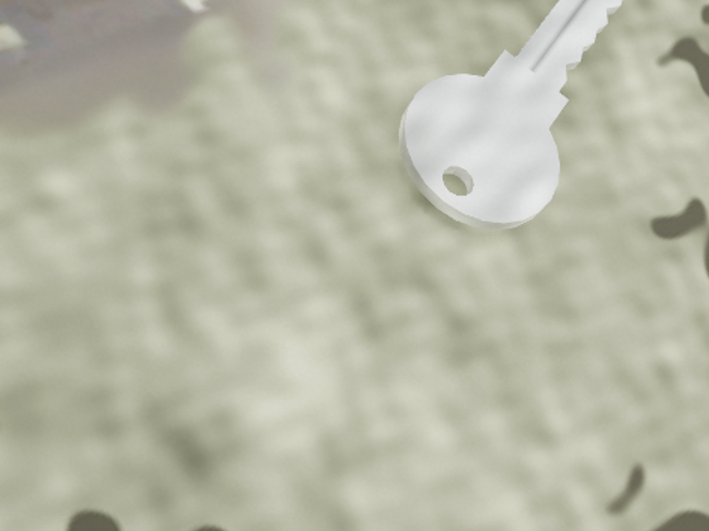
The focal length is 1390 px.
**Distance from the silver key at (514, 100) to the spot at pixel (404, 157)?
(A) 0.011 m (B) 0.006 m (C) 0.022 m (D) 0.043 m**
(C) 0.022 m

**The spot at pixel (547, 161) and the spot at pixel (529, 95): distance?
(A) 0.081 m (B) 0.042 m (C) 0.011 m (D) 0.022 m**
(C) 0.011 m

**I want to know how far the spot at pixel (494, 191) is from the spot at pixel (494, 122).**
0.012 m

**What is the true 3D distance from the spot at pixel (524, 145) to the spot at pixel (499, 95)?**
0.009 m

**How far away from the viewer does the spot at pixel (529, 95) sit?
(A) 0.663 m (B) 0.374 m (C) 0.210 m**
(C) 0.210 m

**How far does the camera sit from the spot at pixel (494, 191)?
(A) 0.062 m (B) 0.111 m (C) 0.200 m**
(C) 0.200 m

